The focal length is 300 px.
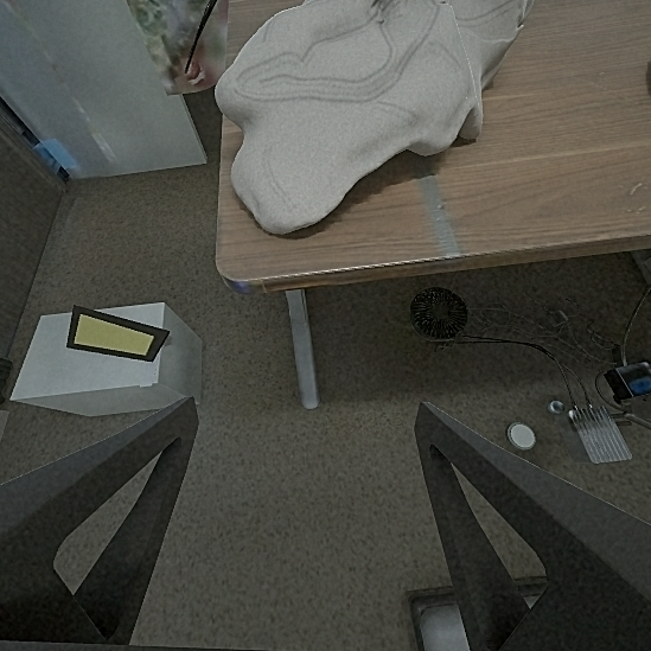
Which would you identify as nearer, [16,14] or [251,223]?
[251,223]

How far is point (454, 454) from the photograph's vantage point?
8.6 cm

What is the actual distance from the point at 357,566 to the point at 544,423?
2.505 feet

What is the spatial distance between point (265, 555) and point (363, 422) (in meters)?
0.503

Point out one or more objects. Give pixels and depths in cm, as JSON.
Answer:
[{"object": "floor fan", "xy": [433, 320], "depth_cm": 113.2}, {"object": "white box", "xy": [69, 363], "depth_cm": 81.9}, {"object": "beige jacket", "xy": [317, 87], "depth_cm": 26.4}]

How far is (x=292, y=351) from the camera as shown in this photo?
116.8 centimetres

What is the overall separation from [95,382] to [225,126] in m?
0.788

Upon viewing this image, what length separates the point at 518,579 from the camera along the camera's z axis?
878 millimetres

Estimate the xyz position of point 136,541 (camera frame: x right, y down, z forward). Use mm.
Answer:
(-54, 61, 80)

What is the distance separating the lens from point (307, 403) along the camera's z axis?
3.437 feet

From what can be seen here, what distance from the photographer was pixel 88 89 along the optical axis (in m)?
1.249

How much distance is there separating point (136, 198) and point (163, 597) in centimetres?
169.6

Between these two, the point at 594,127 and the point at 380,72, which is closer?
the point at 380,72

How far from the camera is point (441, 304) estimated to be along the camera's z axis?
115.2cm

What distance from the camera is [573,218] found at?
30.1 centimetres

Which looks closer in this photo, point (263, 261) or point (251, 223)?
point (263, 261)

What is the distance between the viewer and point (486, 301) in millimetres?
1261

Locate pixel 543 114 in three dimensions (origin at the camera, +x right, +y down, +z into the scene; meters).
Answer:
(0.243, -0.239, 0.367)
